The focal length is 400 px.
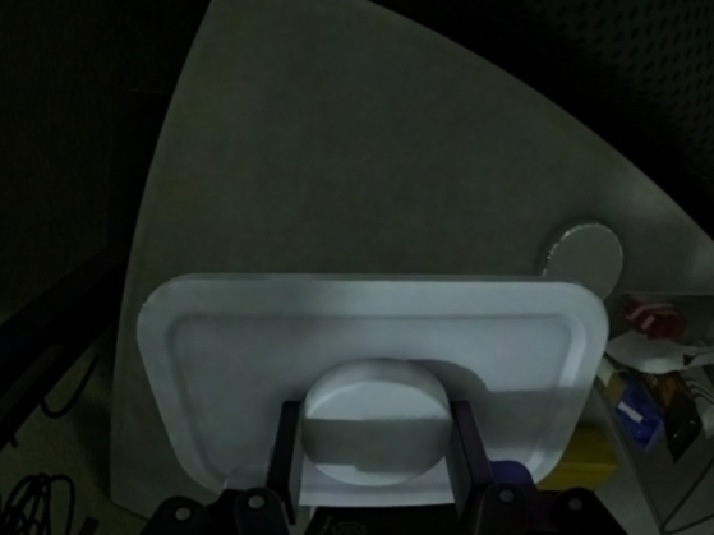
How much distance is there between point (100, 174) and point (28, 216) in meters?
0.245

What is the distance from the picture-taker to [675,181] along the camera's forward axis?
0.530 meters

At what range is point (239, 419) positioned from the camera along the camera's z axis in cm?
13.4

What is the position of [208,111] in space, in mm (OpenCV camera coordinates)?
(-86, -91, 211)

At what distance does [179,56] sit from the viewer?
58.0cm

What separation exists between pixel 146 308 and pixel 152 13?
696 mm

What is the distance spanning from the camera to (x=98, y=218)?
0.690 metres

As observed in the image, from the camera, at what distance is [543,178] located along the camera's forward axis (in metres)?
0.225

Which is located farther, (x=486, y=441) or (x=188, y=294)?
(x=486, y=441)

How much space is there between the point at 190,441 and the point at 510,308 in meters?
0.125

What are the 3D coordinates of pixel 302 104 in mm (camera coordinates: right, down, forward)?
(-31, -91, 211)

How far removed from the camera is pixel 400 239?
241mm

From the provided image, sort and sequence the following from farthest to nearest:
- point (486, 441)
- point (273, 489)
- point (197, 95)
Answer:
point (197, 95), point (486, 441), point (273, 489)

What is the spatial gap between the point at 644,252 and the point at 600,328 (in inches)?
7.18

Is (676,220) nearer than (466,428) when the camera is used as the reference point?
No

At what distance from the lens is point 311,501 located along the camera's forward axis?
14.9 centimetres

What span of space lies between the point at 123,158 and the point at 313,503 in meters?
0.601

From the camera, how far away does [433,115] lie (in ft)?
0.698

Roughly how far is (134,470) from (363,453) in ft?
1.144

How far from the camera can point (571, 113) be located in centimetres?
61.3

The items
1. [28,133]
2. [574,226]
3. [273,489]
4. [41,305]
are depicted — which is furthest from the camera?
[28,133]

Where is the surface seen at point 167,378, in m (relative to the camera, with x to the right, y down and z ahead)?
(-0.065, 0.038, 0.124)

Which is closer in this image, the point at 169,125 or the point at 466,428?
the point at 466,428
